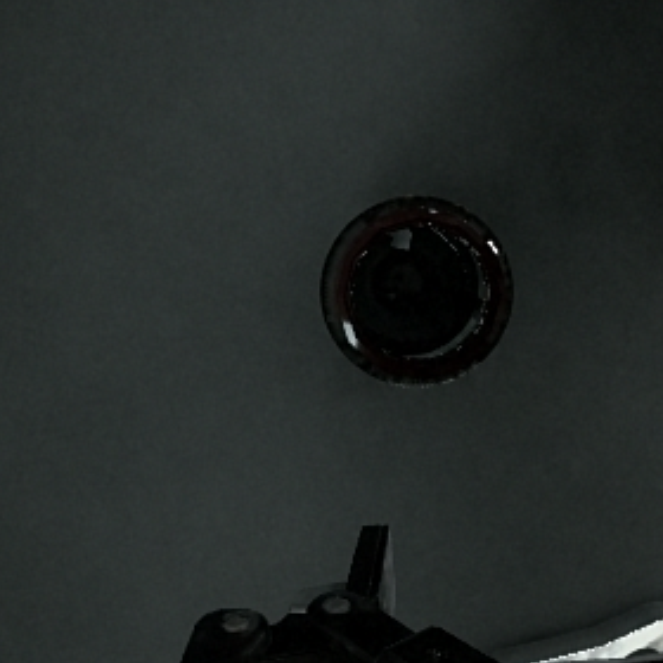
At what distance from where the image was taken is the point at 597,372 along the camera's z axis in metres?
0.276

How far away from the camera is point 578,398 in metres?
0.279

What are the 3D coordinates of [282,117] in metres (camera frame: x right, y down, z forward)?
(-0.025, -0.102, 0.278)

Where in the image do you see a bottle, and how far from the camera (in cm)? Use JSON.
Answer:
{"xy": [406, 320], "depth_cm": 28.1}

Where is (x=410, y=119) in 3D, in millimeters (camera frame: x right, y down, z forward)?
(34, -101, 273)

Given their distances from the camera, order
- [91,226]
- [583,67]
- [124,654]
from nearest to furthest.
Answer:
[583,67] < [91,226] < [124,654]

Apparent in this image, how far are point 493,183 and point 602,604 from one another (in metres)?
0.236

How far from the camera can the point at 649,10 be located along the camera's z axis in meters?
0.254

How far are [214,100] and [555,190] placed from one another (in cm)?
16.8

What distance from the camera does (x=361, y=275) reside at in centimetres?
28.1

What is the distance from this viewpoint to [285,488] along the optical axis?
0.973ft

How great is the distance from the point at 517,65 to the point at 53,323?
0.263 meters

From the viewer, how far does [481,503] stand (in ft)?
0.946

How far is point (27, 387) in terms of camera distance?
0.995ft

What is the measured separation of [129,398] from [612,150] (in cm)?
26.9

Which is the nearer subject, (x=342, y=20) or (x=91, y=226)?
(x=342, y=20)

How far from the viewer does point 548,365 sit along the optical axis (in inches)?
10.96

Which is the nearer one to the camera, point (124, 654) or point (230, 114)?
point (230, 114)
